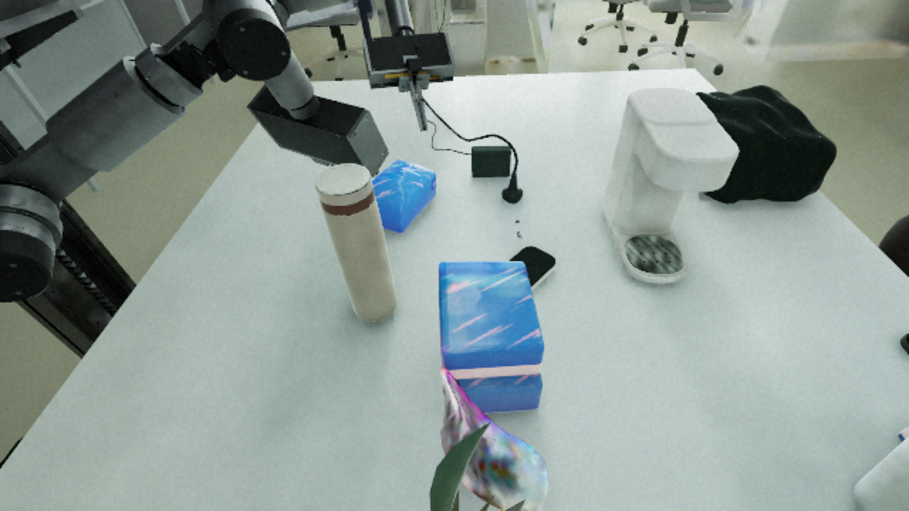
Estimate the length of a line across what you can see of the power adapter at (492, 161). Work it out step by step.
Physical span ≈ 7.5 cm
Endpoints: (471, 161), (510, 161)
Apparent span = 510 − 471 = 39 px
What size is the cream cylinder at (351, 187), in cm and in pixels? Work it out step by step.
Physical span ≈ 5.8 cm
Endpoints: (318, 196), (371, 182)
Apparent span = √((371 − 318)² + (196 − 182)²) = 55 px
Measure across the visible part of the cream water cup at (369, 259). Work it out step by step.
Physical span ≈ 6.2 cm
Endpoints: (339, 268), (388, 255)
Apparent span = √((388 − 339)² + (268 − 255)²) = 51 px
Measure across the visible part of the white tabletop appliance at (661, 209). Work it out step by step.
Physical span ≈ 27.3 cm
Endpoints: (644, 281), (691, 92)
Apparent span = √((691 − 644)² + (281 − 92)²) = 195 px
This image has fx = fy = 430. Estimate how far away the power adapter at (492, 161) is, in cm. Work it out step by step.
Depth = focal length × physical span / apparent span = 430 × 7.5 / 39 = 82.7 cm
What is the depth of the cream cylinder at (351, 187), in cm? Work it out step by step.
Depth = focal length × physical span / apparent span = 430 × 5.8 / 55 = 45.3 cm
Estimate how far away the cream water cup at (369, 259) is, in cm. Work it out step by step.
Depth = focal length × physical span / apparent span = 430 × 6.2 / 51 = 52.3 cm
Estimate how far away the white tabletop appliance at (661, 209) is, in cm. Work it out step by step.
Depth = focal length × physical span / apparent span = 430 × 27.3 / 195 = 60.2 cm
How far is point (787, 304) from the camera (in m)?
0.590
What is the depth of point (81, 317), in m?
0.767
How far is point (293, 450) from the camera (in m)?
0.474
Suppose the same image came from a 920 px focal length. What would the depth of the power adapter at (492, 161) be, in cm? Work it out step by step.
Depth = focal length × physical span / apparent span = 920 × 7.5 / 39 = 176.9 cm
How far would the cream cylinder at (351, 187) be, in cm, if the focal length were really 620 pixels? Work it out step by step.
Depth = focal length × physical span / apparent span = 620 × 5.8 / 55 = 65.4 cm
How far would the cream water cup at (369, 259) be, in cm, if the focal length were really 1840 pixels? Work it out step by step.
Depth = focal length × physical span / apparent span = 1840 × 6.2 / 51 = 223.7 cm
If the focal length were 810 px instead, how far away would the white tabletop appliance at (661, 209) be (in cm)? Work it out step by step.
Depth = focal length × physical span / apparent span = 810 × 27.3 / 195 = 113.4 cm
